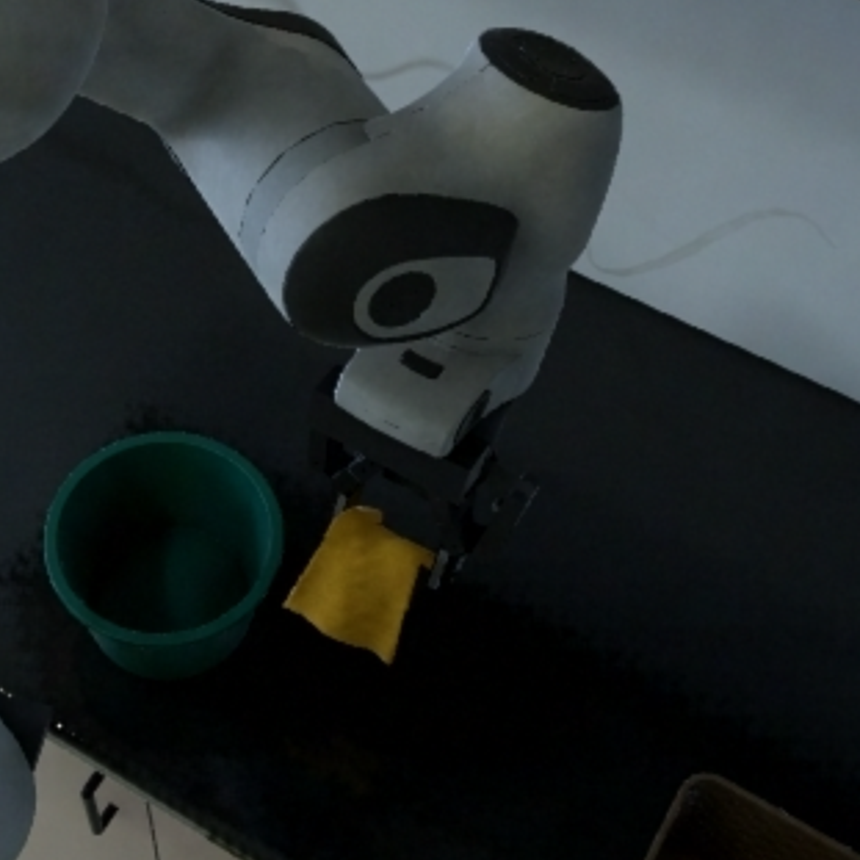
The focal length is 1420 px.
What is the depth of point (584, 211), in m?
0.653
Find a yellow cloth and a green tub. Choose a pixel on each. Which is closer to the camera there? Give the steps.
Yellow cloth: at (374, 601), depth ≈ 86.8 cm
Green tub: at (214, 529), depth ≈ 107.1 cm
Depths: 86.8 < 107.1
Answer: yellow cloth
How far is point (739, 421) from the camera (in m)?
1.146
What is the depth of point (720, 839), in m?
0.931
